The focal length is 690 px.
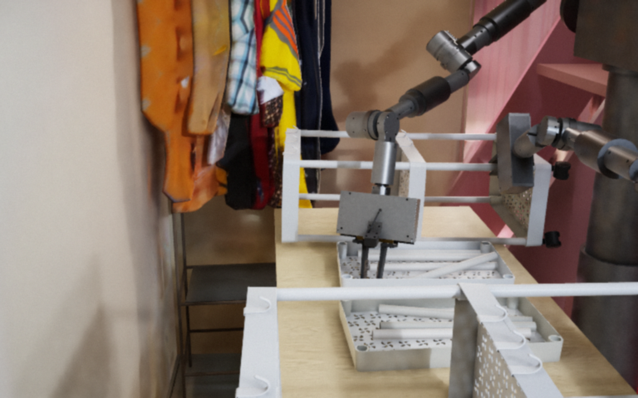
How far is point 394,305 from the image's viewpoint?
122.2 cm

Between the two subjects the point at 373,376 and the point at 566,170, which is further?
the point at 566,170

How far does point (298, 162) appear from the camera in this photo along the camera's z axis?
148.5 centimetres

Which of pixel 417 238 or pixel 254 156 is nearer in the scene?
pixel 417 238

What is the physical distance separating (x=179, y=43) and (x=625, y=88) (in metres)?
1.156

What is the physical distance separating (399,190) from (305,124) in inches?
14.64

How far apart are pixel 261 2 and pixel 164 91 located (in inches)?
14.59

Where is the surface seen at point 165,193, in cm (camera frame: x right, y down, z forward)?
(-45.3, -1.6, 202.7)

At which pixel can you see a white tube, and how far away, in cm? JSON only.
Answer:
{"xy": [390, 334], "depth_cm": 112.9}

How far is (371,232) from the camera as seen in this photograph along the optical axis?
1285 millimetres

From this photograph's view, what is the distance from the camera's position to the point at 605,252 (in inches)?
55.71

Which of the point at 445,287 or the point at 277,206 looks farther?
the point at 277,206

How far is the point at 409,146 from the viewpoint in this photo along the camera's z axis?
1640 millimetres

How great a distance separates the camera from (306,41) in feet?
6.437

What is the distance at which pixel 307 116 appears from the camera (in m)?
2.019

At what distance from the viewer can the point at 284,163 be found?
4.861 ft

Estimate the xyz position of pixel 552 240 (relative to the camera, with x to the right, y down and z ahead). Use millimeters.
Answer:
(522, 94, 1538)

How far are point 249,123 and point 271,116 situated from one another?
0.257 ft
